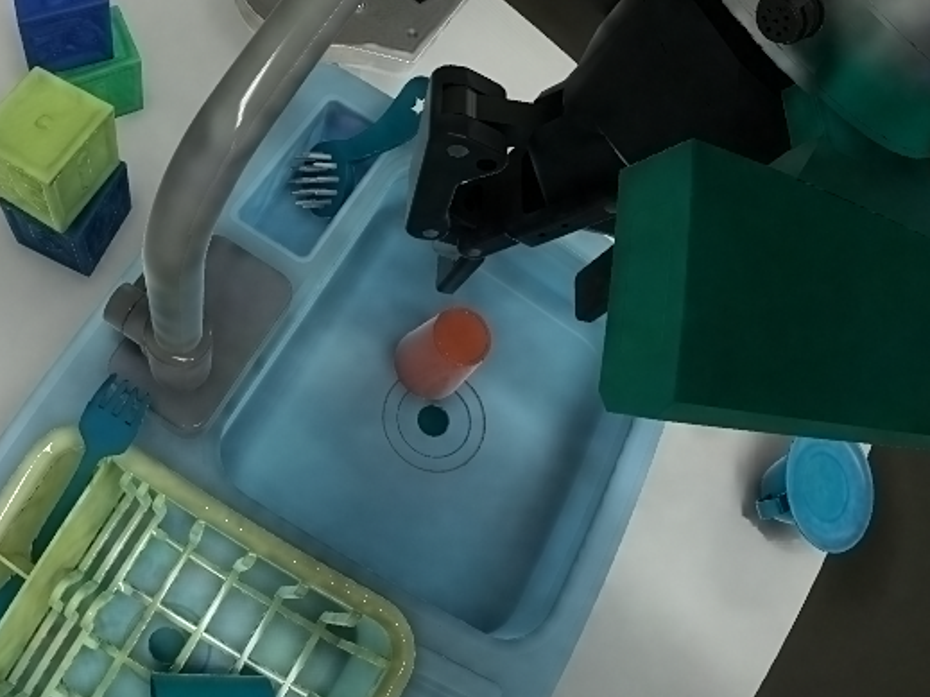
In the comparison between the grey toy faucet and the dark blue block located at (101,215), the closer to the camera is the grey toy faucet.
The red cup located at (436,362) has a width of 3.5 cm.
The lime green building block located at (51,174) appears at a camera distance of 30.4 cm.
